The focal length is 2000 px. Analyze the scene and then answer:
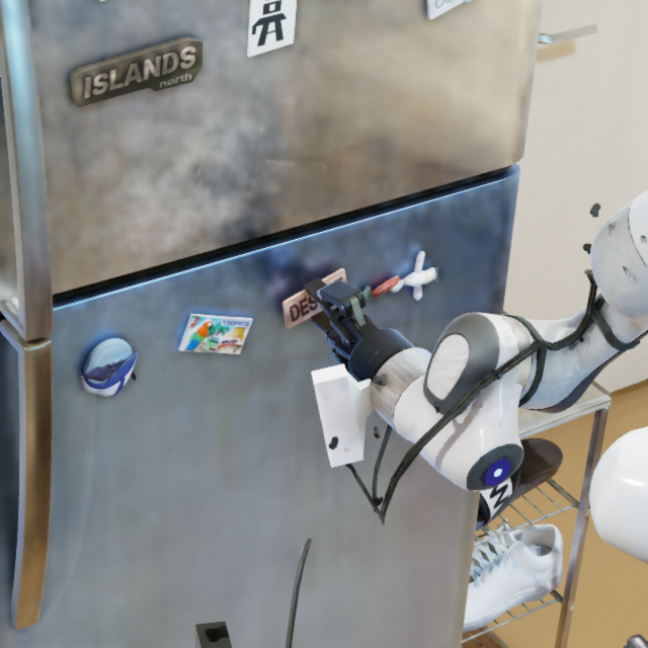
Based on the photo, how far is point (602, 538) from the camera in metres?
1.586

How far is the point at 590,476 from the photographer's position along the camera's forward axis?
3.090 metres

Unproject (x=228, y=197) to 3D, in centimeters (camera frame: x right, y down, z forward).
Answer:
(-10.5, -13.8, 219.5)

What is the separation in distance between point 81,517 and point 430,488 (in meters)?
0.535

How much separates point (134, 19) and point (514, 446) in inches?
22.99

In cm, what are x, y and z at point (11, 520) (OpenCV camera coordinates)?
(-35.2, 22.2, 225.7)

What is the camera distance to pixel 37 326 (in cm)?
205.7

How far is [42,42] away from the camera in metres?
1.962

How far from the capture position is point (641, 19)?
3628 mm

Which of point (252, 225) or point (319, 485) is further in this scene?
point (319, 485)

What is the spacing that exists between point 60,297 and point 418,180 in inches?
18.12

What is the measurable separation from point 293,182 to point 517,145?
0.326 meters

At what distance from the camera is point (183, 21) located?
2043 mm

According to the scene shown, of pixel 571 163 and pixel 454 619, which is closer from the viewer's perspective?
pixel 454 619

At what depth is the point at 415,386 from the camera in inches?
84.16

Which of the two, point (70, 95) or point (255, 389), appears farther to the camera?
point (255, 389)

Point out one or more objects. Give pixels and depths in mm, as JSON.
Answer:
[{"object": "shoe rack", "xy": [536, 424], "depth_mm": 2955}, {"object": "colourful rectangular magnet", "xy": [199, 330], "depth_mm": 2252}, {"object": "whale magnet", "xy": [108, 361], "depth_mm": 2203}, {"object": "white magnet", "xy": [265, 13], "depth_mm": 2090}, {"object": "airplane magnet", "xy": [396, 284], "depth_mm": 2396}]

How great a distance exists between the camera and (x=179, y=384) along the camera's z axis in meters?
2.294
